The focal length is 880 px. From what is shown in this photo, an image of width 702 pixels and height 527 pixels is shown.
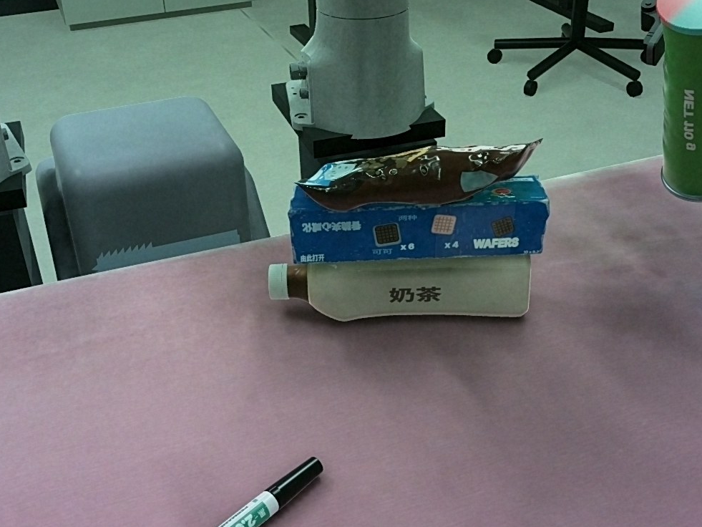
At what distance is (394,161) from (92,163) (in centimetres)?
44.1

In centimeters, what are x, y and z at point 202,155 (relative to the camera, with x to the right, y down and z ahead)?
(-17.0, -12.5, 100.6)

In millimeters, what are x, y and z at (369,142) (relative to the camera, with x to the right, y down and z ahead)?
(23, -147, 1059)

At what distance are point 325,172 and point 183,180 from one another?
0.345 metres

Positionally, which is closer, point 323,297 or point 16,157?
point 323,297

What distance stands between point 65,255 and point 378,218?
1.666ft

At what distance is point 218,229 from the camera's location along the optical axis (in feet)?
3.440

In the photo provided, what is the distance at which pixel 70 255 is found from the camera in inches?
41.52

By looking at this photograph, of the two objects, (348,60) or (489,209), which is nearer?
(489,209)

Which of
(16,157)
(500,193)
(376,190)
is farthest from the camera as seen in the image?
(16,157)

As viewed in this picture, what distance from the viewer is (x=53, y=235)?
106.0 cm

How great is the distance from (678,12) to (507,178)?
0.575 ft

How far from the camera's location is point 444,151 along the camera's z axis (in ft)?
2.249

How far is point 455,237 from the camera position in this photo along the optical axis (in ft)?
2.340

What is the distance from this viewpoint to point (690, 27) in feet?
2.110

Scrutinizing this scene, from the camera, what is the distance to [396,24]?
1.005 m

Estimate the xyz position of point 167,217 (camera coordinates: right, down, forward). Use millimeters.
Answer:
(-214, -54, 1016)

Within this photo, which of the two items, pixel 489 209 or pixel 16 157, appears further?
pixel 16 157

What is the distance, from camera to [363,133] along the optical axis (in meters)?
1.045

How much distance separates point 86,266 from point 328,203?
1.498ft

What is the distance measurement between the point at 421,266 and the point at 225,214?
38.1 centimetres

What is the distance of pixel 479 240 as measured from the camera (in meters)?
0.714

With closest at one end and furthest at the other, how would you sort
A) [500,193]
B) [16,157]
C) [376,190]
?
1. [376,190]
2. [500,193]
3. [16,157]
